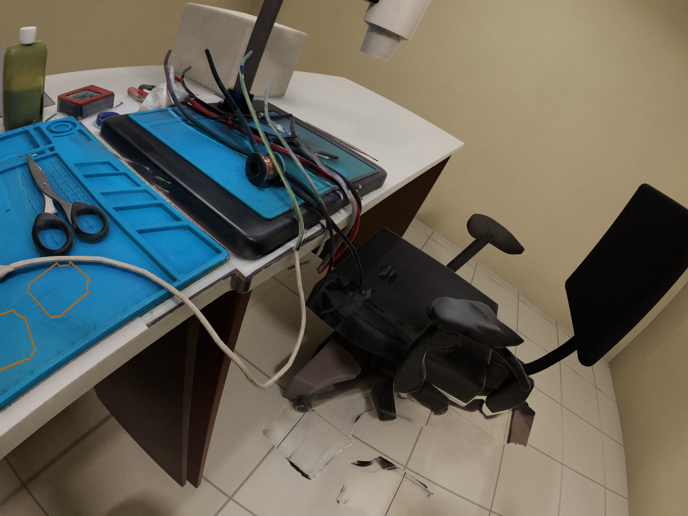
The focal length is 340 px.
Tell me which of the scissors at (x=80, y=209) and the white charging cable at (x=33, y=261) is more distant from the lens.
(a) the white charging cable
(b) the scissors

b

Along the viewing direction, how far away is the green liquid bottle at (x=16, y=95)?
(a) 4.1 inches
(b) 0.9 inches
(c) 1.9 inches
(d) 8.9 inches

d

Point (x=654, y=209) — depth?
(a) 16.8 inches
(b) 26.2 inches

b

Which is closest to the camera between point (x=30, y=253) and point (x=194, y=123)?
(a) point (x=30, y=253)
(b) point (x=194, y=123)

a

What's the distance to point (x=245, y=119) from the camera position?
(a) 29.0 inches
(b) 17.2 inches
(c) 10.1 inches

b

